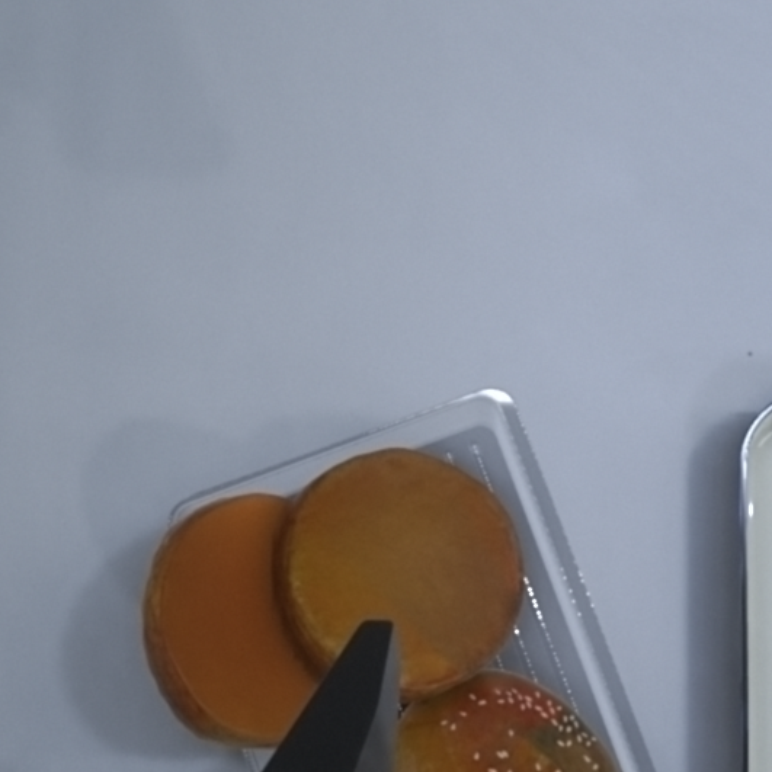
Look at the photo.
Question: left or right to line up w/ the brown plain bun located at (370, 538)?
Answer: Left.

Question: For the fingertips, which is closer: the spot at (497, 13) or the spot at (606, 535)?
Answer: The spot at (606, 535).

